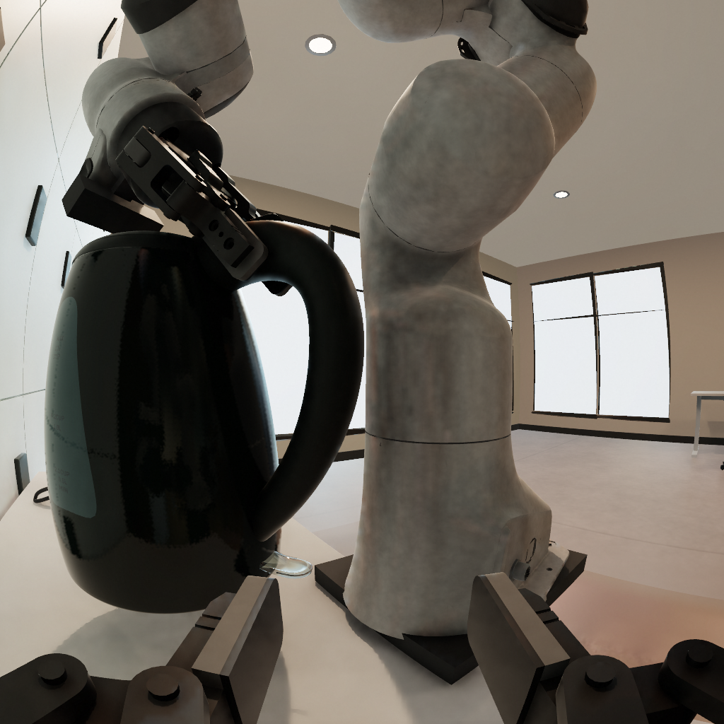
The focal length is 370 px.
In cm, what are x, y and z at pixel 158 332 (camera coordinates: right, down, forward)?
(-9.6, -1.4, 15.7)

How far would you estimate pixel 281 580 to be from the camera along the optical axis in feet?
0.97

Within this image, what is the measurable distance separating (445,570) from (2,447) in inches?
22.39

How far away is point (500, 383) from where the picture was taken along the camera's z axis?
22.7 centimetres

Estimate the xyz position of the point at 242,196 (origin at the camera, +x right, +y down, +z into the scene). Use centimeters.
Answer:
(-7.9, -10.9, 21.8)

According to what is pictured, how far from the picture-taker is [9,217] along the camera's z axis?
1.003 ft

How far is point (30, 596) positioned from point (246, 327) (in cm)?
30.3

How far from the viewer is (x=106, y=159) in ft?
0.67

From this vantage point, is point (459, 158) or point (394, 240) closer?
point (459, 158)

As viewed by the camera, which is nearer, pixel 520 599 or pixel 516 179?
pixel 520 599

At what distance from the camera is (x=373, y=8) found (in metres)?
0.26

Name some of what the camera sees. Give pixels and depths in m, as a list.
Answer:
- black electric kettle [156, 394]: 0.150 m

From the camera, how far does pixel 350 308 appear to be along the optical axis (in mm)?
172

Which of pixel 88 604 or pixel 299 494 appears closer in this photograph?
pixel 299 494

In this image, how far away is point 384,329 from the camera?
240mm

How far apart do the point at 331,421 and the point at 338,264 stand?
7.5cm

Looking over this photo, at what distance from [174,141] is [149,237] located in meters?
0.08

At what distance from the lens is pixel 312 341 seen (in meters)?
0.17
